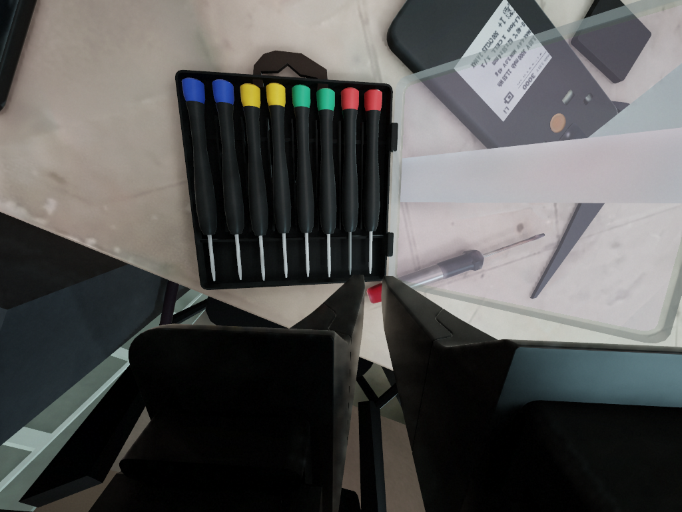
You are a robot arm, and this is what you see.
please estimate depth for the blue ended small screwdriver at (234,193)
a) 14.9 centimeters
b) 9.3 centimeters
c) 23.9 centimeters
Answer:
a
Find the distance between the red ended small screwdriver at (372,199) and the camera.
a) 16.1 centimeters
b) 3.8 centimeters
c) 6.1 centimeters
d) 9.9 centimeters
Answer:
a
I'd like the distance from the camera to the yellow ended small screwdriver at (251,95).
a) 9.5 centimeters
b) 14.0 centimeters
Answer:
b
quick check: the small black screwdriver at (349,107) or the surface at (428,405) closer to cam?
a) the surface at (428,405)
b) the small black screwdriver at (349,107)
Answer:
a
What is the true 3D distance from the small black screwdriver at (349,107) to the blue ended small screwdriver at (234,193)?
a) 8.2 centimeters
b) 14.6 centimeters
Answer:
a
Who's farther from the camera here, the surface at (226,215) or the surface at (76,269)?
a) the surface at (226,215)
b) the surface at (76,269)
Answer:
b
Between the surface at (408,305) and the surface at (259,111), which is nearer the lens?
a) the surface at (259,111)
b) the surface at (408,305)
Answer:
b
